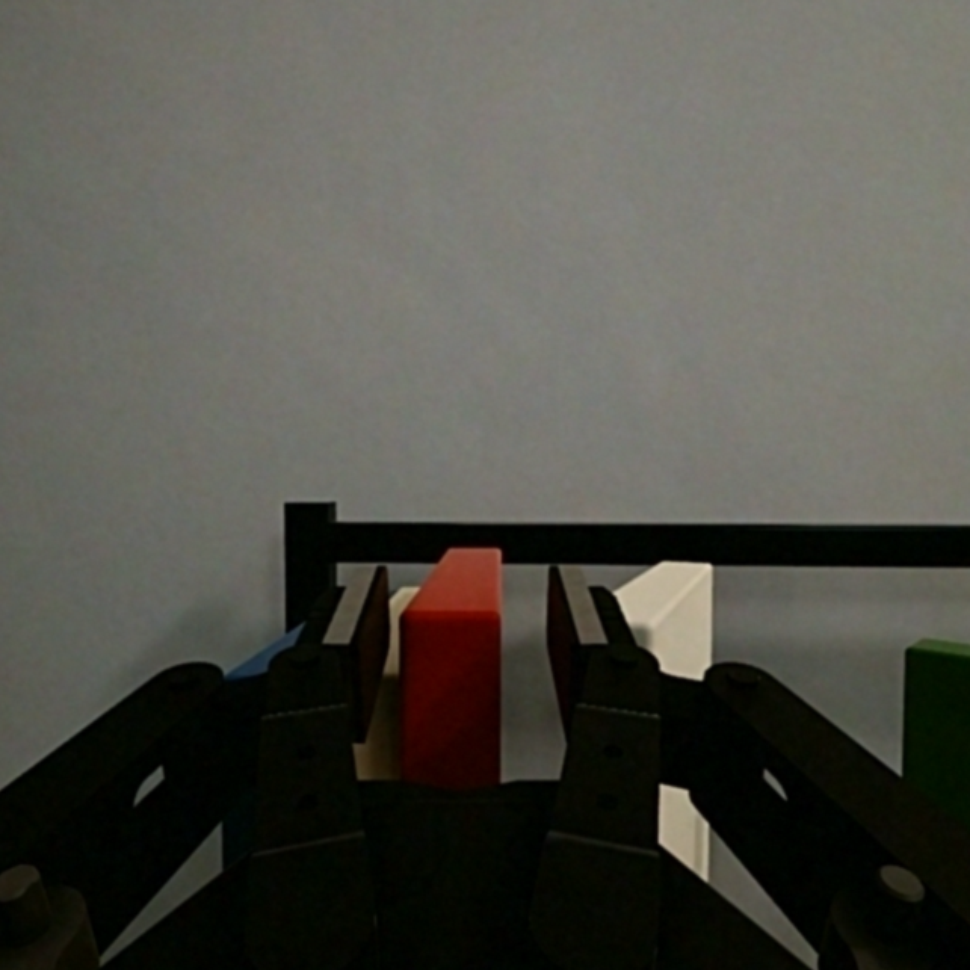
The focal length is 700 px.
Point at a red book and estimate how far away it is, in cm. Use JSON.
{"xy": [449, 697], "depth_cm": 15.7}
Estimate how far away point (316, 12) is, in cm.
38.3
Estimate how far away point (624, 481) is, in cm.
38.2
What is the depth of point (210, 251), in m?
0.392
